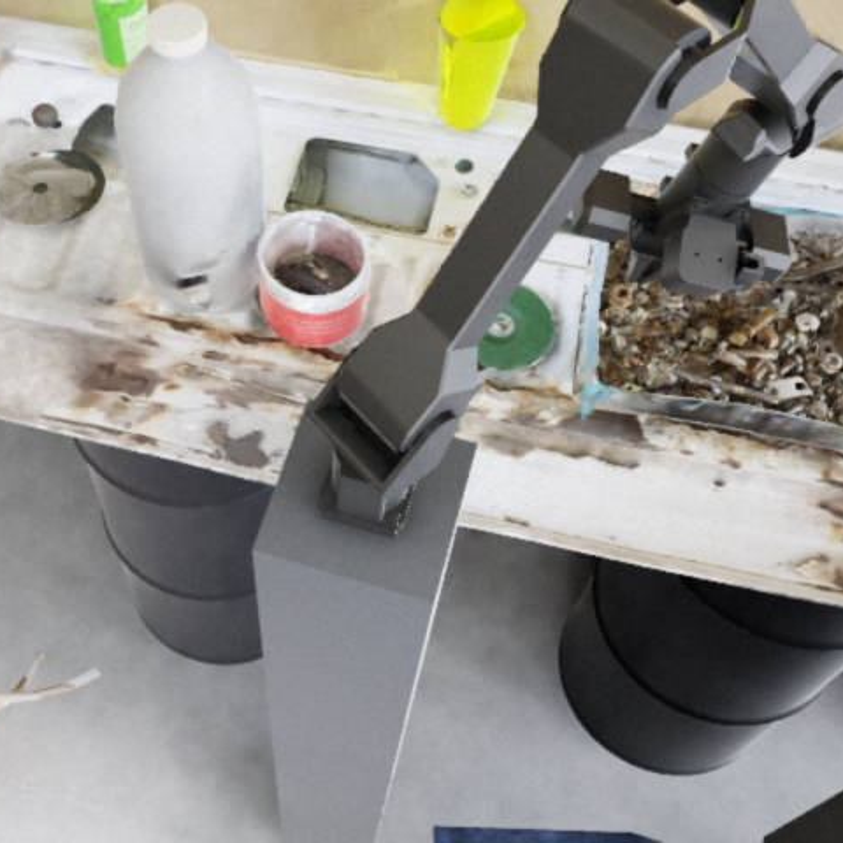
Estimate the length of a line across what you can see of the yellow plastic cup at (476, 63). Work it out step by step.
Real span ≈ 6.6 cm
Opposite edges: (439, 62), (507, 64)
Apparent span = sqrt((507 - 439)^2 + (64 - 62)^2) = 68 px
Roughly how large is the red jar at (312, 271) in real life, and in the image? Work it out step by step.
Real span ≈ 12.4 cm
Opposite edges: (312, 210), (312, 347)
Apparent span = 347 - 210 = 137 px
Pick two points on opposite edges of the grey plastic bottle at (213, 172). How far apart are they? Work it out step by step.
Real span ≈ 11.7 cm
Opposite edges: (126, 183), (263, 167)
Apparent span = sqrt((263 - 126)^2 + (183 - 167)^2) = 138 px
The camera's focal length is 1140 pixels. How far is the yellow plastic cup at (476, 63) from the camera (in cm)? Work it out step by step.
Distance = focal length * real span / apparent span = 1140 * 6.6 / 68 = 110.6 cm
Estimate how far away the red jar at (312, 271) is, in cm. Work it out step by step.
Distance = focal length * real span / apparent span = 1140 * 12.4 / 137 = 103.2 cm
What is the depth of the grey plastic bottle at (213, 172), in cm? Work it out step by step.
Distance = focal length * real span / apparent span = 1140 * 11.7 / 138 = 96.7 cm
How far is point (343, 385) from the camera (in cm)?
77.2
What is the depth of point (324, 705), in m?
1.127
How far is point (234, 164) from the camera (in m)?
0.930
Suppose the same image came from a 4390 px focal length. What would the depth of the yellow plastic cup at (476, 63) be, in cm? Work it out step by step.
Distance = focal length * real span / apparent span = 4390 * 6.6 / 68 = 426.1 cm
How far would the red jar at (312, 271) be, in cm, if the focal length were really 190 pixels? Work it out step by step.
Distance = focal length * real span / apparent span = 190 * 12.4 / 137 = 17.2 cm
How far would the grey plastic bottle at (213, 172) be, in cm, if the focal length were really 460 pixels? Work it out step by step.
Distance = focal length * real span / apparent span = 460 * 11.7 / 138 = 39.0 cm
